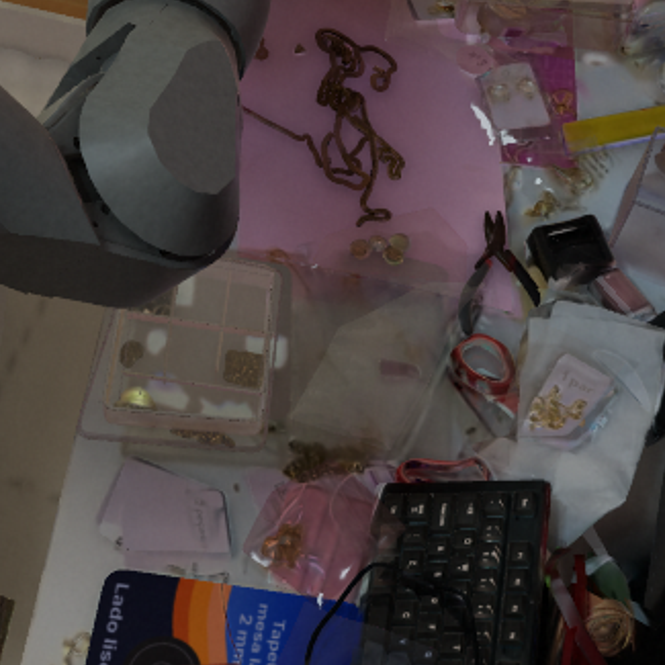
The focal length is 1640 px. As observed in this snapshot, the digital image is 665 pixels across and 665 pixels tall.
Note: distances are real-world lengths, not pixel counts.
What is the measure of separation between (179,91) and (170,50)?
3.1 centimetres

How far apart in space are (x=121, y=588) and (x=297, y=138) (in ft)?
1.304

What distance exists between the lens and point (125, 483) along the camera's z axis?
1210 mm

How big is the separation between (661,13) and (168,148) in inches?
26.49

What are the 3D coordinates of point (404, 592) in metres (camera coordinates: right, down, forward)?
(0.051, 0.184, 1.170)

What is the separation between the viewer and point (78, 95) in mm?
875

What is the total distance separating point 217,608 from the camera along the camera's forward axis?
3.874 feet

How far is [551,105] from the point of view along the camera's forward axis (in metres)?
1.400

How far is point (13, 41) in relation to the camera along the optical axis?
2025mm

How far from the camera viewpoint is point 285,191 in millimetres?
1332

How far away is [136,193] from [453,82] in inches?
23.55

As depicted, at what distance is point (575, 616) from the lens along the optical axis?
1140 mm

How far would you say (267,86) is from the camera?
1372 millimetres

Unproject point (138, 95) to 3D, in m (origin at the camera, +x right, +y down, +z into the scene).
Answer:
(-0.101, -0.124, 0.872)
